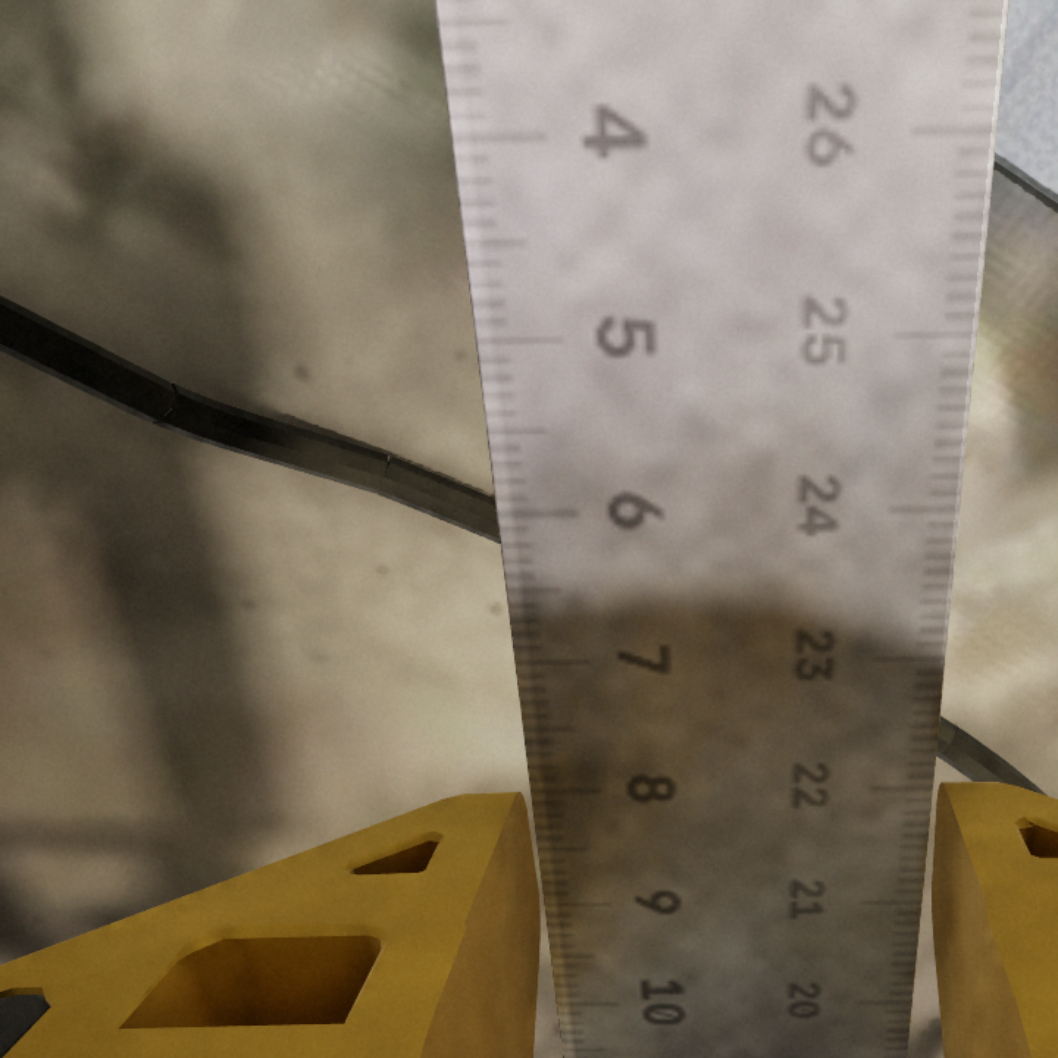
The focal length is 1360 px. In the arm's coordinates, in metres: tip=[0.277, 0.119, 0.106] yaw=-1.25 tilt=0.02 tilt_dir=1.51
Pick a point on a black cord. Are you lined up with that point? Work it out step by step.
Black cord: pixel (41, 350)
Where the gripper would land: (744, 247)
Gap right in the picture ≈ -0.091 m
Gap up in the picture ≈ -0.002 m
Picture right, in the arm's axes = (cos(yaw), sin(yaw)) = (cos(-1.25), sin(-1.25)) = (0.315, -0.949)
Picture up, in the arm's axes = (-sin(yaw), cos(yaw)) = (0.949, 0.315)
Move = gap right * picture right + gap up * picture up = -0.091 * (0.315, -0.949) + (-0.002) * (0.949, 0.315) = (-0.031, 0.086) m
Goal = tip + move = (0.277, 0.119) + (-0.031, 0.086) = (0.246, 0.205) m
Length of the move = sqrt((-0.031)^2 + 0.086^2) = 0.091 m
Lined up (within 0.02 m)? 0.091 >= 0.02, so no
